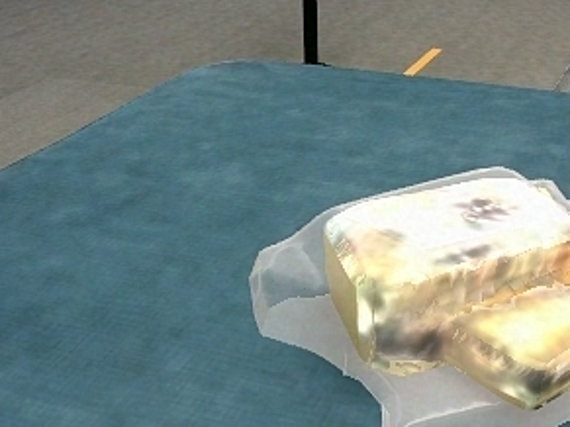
Along the depth axis, the point at <463, 98> lies beyond the clear plastic bag at <392, 275> by 26 centimeters.
Relative to the camera, the point at <108, 149> sits at a depth of 45 centimeters.
The camera is separated from the point at <400, 171> by 41 centimeters.
Comparing the point at <269, 183> with the point at <165, 412>, the object at greater depth is the point at <269, 183>.
From where the picture was taken, the point at <255, 230> is about 36 centimeters away.
The clear plastic bag at <392, 275> and the point at <269, 183> are 17 centimeters apart.
The distance between the lens and the point at <71, 284> is 33 centimeters.
